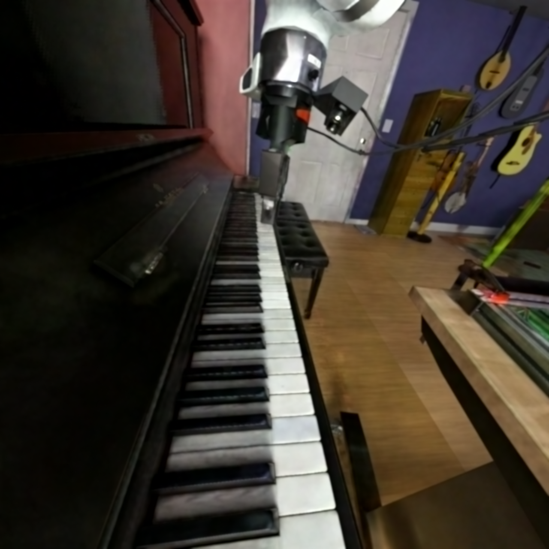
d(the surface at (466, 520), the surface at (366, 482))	427 millimeters
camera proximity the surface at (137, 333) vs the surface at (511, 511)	The surface at (137, 333)
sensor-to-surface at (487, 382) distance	294 millimeters
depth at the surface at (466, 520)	336 millimeters
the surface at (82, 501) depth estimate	111 millimeters
